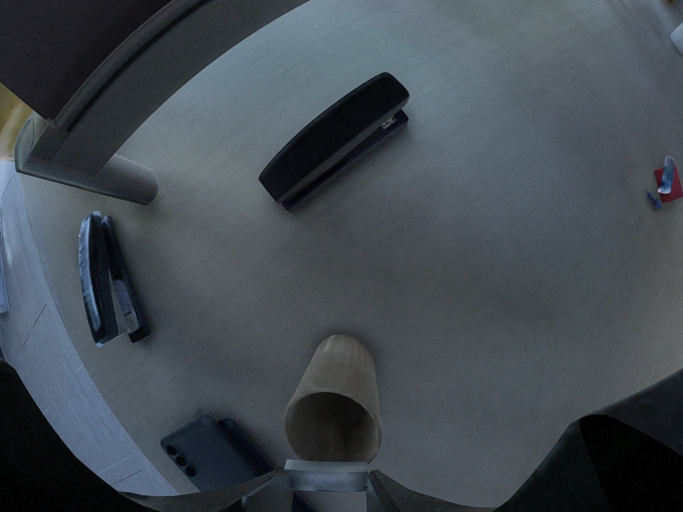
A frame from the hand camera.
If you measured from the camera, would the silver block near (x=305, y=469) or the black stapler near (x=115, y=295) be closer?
the silver block
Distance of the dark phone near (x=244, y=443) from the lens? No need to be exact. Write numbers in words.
twenty-two centimetres
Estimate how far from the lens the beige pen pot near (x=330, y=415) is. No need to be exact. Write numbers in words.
eighteen centimetres
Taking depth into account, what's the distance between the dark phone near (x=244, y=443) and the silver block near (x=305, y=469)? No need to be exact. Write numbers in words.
eighteen centimetres
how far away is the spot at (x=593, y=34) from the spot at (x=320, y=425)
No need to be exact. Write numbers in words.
fifty-two centimetres
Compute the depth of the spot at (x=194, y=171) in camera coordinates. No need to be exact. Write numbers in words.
twenty-four centimetres
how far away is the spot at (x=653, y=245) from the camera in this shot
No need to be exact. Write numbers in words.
twenty-one centimetres
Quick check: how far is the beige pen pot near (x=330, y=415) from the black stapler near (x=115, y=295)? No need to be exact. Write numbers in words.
twenty-one centimetres
